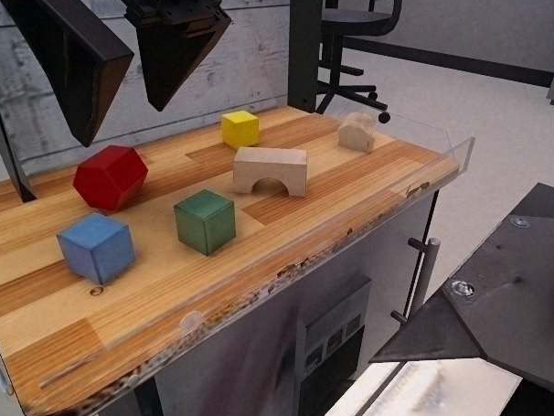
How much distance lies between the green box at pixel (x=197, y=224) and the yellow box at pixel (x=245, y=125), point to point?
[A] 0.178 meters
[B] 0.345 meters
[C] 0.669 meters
[A]
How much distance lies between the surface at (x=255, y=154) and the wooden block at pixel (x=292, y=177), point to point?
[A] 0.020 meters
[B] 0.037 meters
[B]
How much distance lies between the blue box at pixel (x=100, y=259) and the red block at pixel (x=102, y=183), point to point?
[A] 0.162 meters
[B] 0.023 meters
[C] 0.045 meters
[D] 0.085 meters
[D]
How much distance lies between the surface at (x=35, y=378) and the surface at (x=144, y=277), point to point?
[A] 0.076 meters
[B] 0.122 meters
[A]
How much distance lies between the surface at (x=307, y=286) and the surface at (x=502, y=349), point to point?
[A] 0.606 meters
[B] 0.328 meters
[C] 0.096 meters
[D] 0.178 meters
[D]
